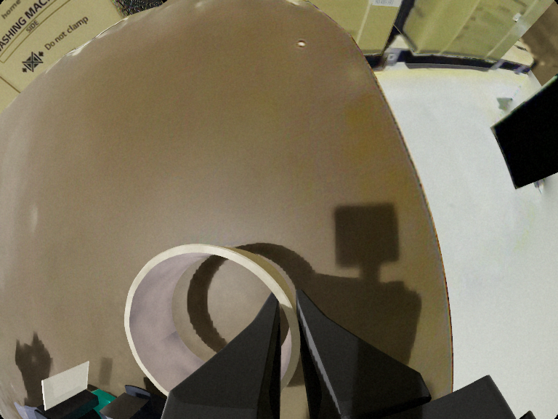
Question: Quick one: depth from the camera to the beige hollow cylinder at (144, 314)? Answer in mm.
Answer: I'd estimate 104mm.

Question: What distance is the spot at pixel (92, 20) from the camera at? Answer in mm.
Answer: It's 372mm away.

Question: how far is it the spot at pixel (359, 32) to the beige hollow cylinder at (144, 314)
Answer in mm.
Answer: My estimate is 1053mm.

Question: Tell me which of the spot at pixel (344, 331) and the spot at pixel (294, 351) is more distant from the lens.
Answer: I'd go with the spot at pixel (294, 351).

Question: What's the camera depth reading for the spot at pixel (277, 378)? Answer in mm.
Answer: Looks like 78mm.

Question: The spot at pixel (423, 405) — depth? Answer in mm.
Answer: About 27mm from the camera.

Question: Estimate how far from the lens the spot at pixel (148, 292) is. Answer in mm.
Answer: Maybe 106mm.

